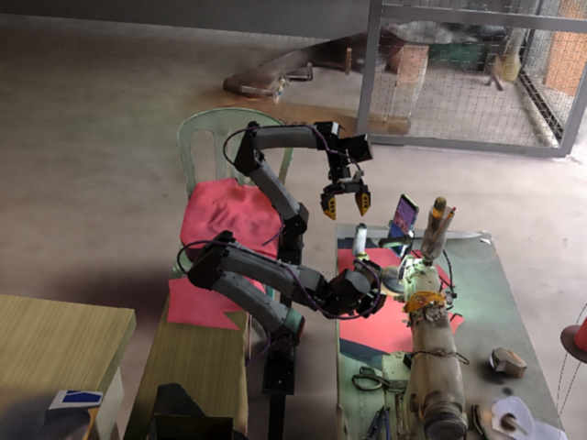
what is distance of the surface at (209,274) to the camera 1.37 metres
What is the depth value of the large scissors at (394,388)? 1.48 metres
How much greater is the camera distance to the light green plastic chair at (238,121) than to the open box at (198,433)? 0.89 metres
which is deeper the phone at (404,216) or the surface at (233,225) the surface at (233,225)
How far is the surface at (234,384) from where the picture was taken? 1.90 metres
